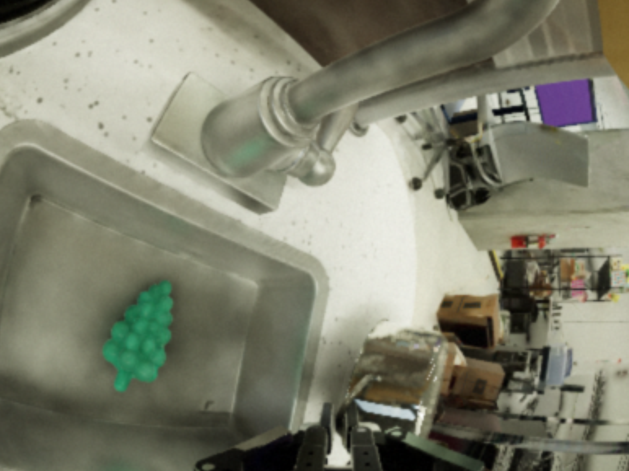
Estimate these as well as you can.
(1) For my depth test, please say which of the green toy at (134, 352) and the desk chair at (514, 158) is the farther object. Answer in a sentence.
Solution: That would be the desk chair.
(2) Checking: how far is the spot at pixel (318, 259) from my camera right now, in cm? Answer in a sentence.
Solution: The depth is 23.9 cm.
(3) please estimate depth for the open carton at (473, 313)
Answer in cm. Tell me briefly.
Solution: Estimated at 168.4 cm.
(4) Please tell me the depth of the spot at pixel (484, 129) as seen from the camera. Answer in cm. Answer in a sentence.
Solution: I'd say 134.7 cm.
